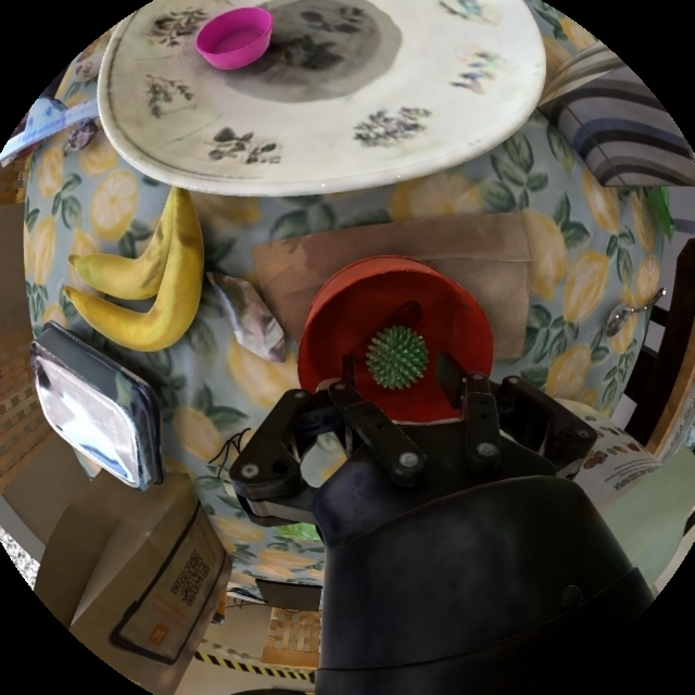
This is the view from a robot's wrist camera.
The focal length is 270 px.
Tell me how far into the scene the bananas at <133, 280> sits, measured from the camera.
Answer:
The camera is 165 millimetres from the bananas at <133, 280>.
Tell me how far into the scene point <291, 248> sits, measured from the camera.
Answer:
The camera is 191 millimetres from point <291, 248>.
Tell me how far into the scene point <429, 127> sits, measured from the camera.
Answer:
The camera is 130 millimetres from point <429, 127>.
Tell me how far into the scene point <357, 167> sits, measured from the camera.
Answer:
The camera is 127 millimetres from point <357, 167>.
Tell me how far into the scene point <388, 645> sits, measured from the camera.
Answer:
The camera is 22 millimetres from point <388, 645>.
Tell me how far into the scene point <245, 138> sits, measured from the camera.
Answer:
The camera is 139 millimetres from point <245, 138>.
